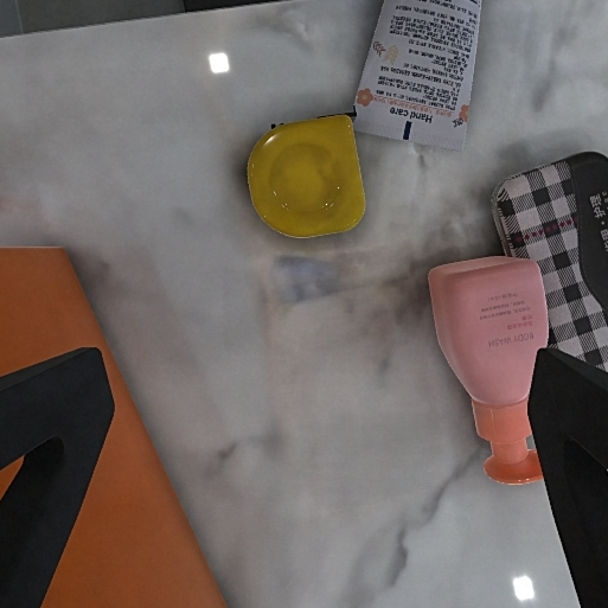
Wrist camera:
Q1. What is the up/down distance the TCP must travel in the tool frame to align with the white lotion tube at column 410, row 104? Answer in inches. Tell me briefly.
A1. Just 0.9 inches up.

Q2. What's the distance to the white lotion tube at column 410, row 104 from the camera position? Answer in inches. Tell me briefly.
A2. 8.9 inches from the camera.

Q3. How much further along its pointing direction must the tool tip go to reach the level of the yellow tape measure? Answer in inches. Tell me briefly.
A3. 5.1 inches along the approach axis.

Q4. Say the depth of the pink pump bottle. Answer in inches. Tell me briefly.
A4. 7.8 inches.

Q5. After a 10 inches push forward along its pointing axis, is the end effector still shy of the spot at pixel column 580, row 186? Answer yes or no.
A5. No

Q6. How far is it from the fingertips to the spot at pixel column 110, row 352? Answer in inches. Answer in a sentence.
A6. Distance is 6.5 inches.

